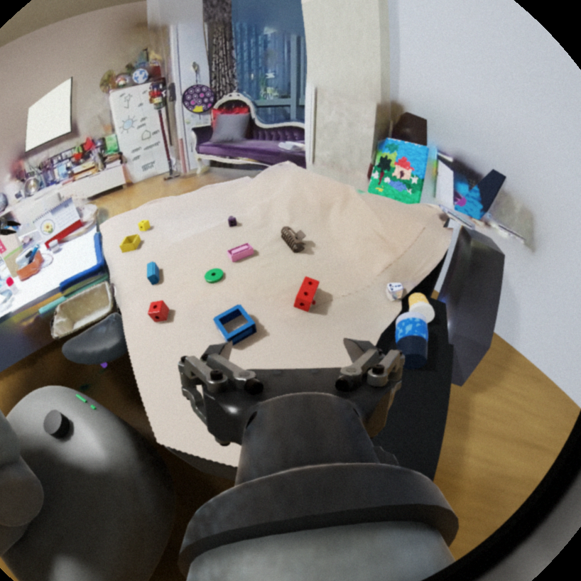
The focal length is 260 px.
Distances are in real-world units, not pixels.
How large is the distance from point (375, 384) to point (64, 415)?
0.63 meters

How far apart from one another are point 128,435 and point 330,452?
56.4cm

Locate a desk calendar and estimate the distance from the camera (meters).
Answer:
[67, 223], 1.008 meters

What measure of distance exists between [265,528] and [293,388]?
0.09 metres

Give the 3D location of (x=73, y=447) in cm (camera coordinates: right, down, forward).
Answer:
(-43.5, 31.7, 33.7)

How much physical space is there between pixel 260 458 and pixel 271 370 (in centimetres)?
7.7

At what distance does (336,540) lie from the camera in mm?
28

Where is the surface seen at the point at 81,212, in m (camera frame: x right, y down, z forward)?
(-1.314, -0.511, 1.255)

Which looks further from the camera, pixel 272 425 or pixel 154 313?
pixel 154 313

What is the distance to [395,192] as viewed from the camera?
88.5 centimetres

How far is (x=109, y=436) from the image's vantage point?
38.3cm

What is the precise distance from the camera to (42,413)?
0.38m

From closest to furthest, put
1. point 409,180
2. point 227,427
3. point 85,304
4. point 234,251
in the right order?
point 227,427 → point 234,251 → point 85,304 → point 409,180

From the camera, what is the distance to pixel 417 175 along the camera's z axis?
79.7cm

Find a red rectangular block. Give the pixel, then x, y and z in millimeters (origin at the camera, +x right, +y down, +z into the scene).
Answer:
(305, 300), at (32, 20, 546)

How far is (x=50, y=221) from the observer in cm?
92.9

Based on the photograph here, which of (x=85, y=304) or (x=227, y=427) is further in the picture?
(x=85, y=304)

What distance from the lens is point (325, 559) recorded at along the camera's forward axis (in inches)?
0.97

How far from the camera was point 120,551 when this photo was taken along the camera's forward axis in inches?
8.77
